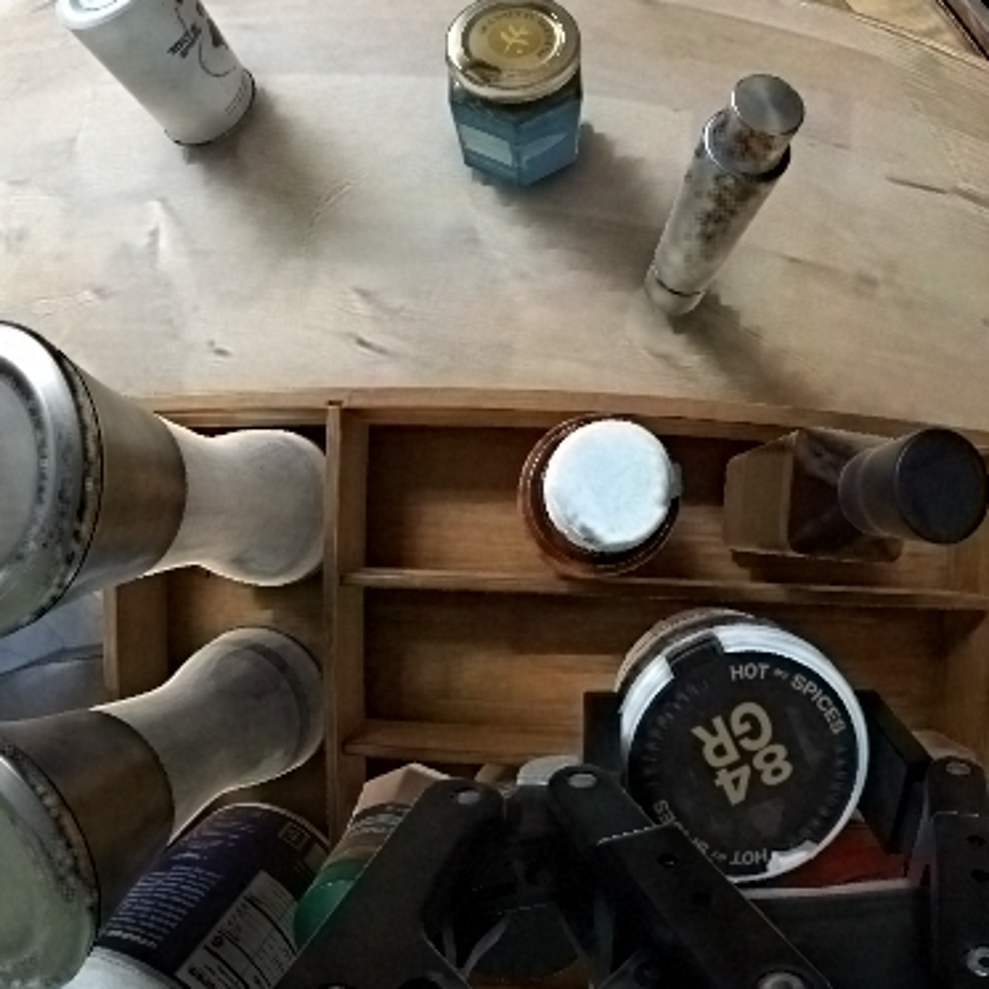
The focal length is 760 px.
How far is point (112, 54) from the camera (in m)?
0.21
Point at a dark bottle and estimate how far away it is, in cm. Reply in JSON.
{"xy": [804, 513], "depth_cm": 21.1}
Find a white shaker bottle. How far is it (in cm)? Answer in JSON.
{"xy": [189, 57], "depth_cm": 23.8}
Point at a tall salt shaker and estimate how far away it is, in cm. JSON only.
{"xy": [261, 478], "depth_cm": 23.6}
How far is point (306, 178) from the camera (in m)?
0.30
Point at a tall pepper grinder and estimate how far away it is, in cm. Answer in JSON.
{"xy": [239, 738], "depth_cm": 23.5}
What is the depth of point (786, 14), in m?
0.30
